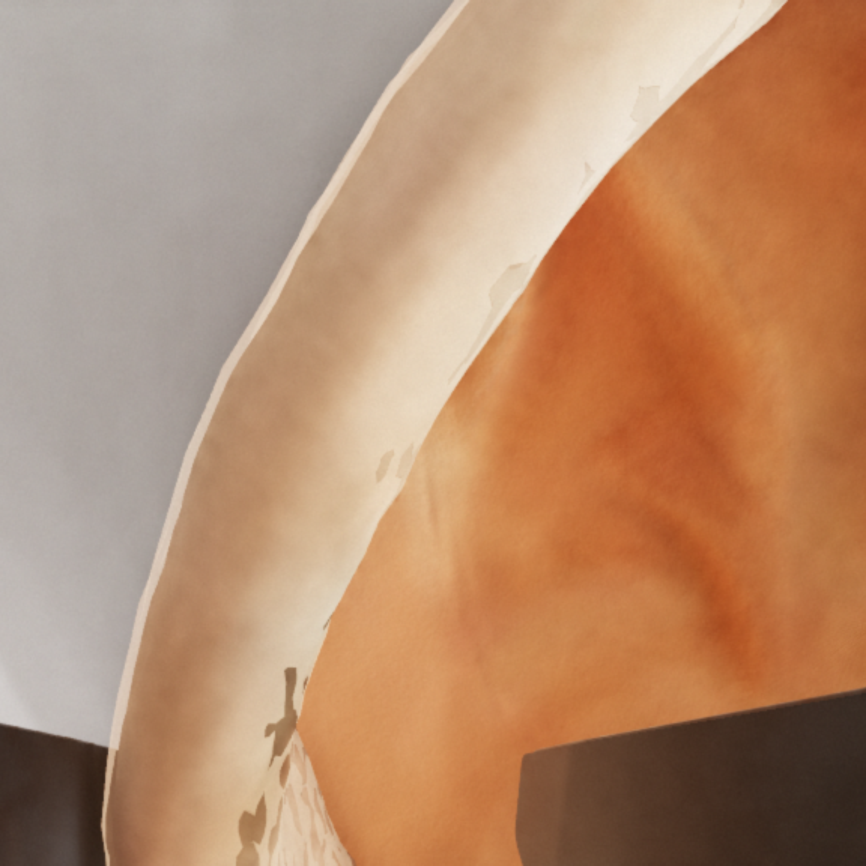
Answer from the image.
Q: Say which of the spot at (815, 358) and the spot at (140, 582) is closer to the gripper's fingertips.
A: spot at (140, 582)
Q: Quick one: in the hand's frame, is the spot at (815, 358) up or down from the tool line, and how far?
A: up 3.9 cm
